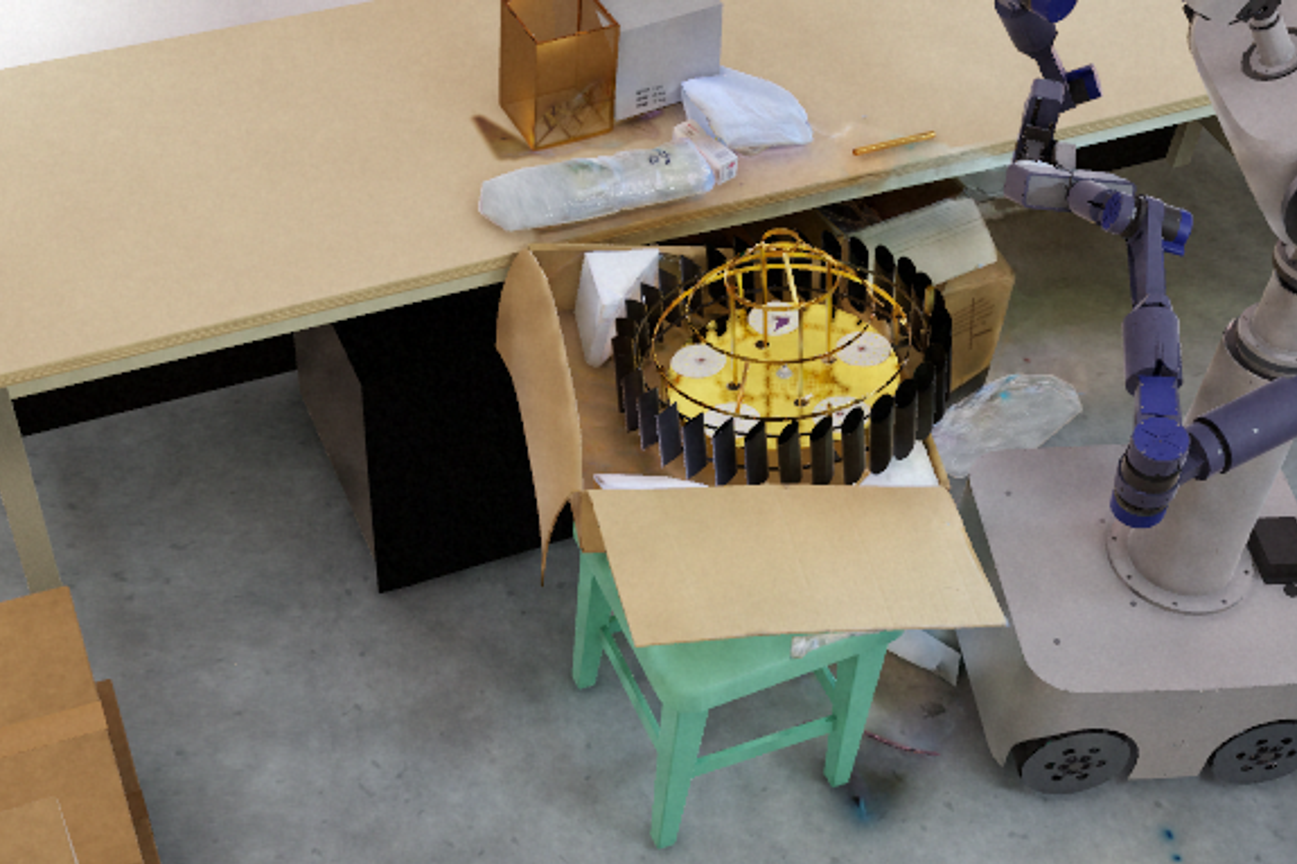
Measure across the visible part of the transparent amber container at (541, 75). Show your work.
Actual size ≈ 19.8 cm
Edge pixels: (499, 75), (615, 75)
Size in the image = 615 - 499 = 116 px
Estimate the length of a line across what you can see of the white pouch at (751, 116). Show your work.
Actual size ≈ 22.8 cm
Edge pixels: (681, 93), (811, 136)
Size in the image = √((811 - 681)² + (136 - 93)²) = 137 px
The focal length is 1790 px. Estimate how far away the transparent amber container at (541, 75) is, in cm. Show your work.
Distance = focal length × actual size / size in the image = 1790 × 19.8 / 116 = 305.5 cm
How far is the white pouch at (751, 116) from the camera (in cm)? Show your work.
Distance = focal length × actual size / size in the image = 1790 × 22.8 / 137 = 297.9 cm
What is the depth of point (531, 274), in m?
2.700
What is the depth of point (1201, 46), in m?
2.380
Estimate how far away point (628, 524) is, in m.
2.364
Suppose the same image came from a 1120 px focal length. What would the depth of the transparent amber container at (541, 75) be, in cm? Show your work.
Distance = focal length × actual size / size in the image = 1120 × 19.8 / 116 = 191.2 cm
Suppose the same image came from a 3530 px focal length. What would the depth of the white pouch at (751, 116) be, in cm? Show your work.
Distance = focal length × actual size / size in the image = 3530 × 22.8 / 137 = 587.5 cm
